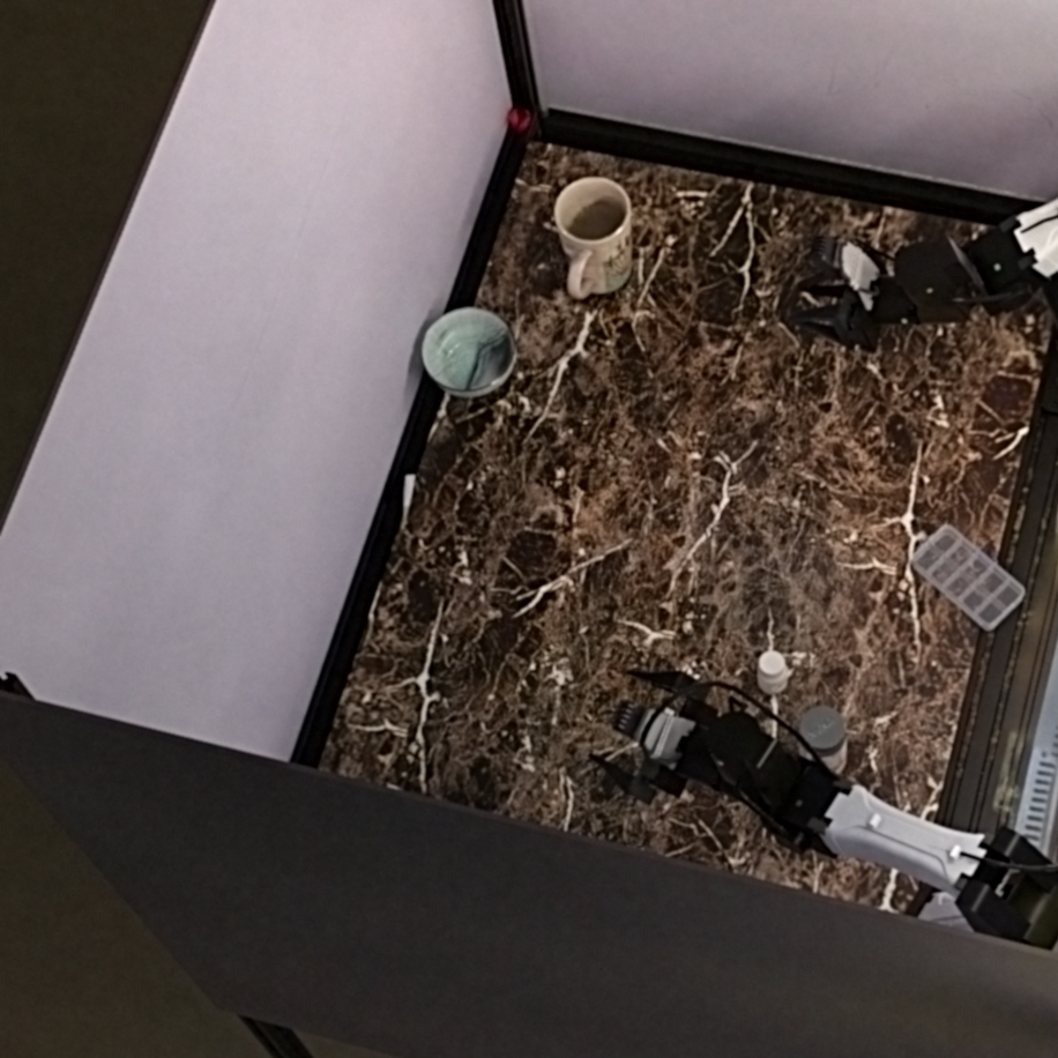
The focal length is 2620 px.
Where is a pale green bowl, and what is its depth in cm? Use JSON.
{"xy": [468, 352], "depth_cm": 323.4}
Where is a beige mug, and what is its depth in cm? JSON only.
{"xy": [587, 248], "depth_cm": 315.0}
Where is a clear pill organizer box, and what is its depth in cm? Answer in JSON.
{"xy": [952, 556], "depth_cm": 306.0}
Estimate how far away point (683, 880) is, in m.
2.009
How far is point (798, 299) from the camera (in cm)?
323.8
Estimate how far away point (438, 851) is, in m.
2.132
